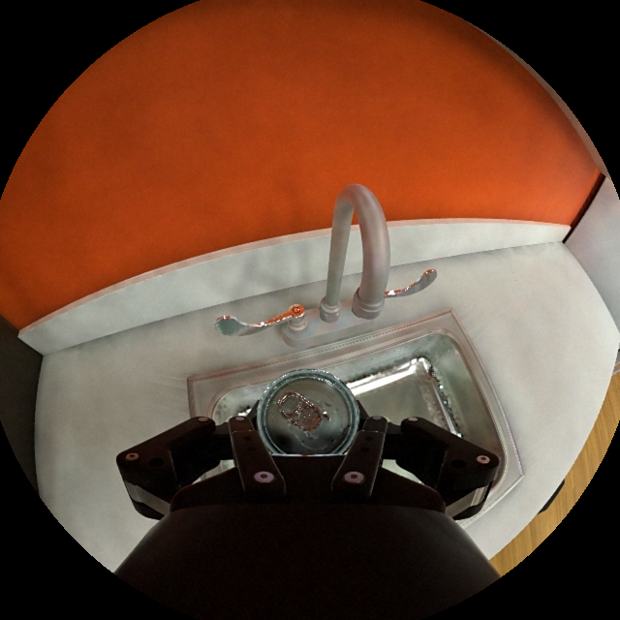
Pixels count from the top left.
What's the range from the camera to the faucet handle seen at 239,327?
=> 26.3 centimetres.
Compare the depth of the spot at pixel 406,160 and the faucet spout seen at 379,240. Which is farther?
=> The spot at pixel 406,160.
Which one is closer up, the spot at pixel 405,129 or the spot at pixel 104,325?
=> The spot at pixel 405,129.
